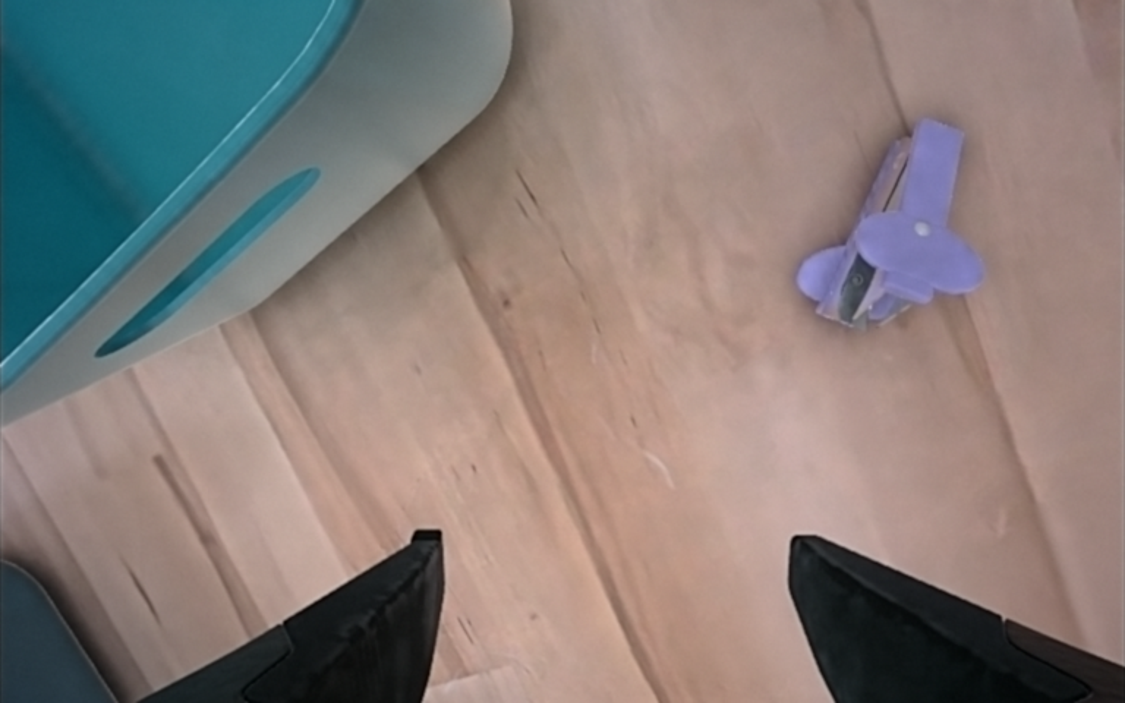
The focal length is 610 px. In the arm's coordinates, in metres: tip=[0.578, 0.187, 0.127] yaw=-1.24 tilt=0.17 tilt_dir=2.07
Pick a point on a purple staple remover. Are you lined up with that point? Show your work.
Purple staple remover: at (911, 188)
Spot straight below the gripper: (635, 400)
Error right in the image ~ 0.067 m
Error up in the image ~ 0.067 m
Image right, in the arm's axes = (cos(yaw), sin(yaw)) = (cos(-1.24), sin(-1.24)) = (0.325, -0.946)
Image up, in the arm's axes = (-sin(yaw), cos(yaw)) = (0.946, 0.325)
Move = error right * image right + error up * image up = 0.067 * (0.325, -0.946) + 0.067 * (0.946, 0.325) = (0.085, -0.042) m
New position = tip + move = (0.578, 0.187) + (0.085, -0.042) = (0.663, 0.145) m
Length of the move = sqrt(0.085**2 + (-0.042)**2) = 0.095 m
Lined up (within 0.02 m)? 0.095 >= 0.02, so no
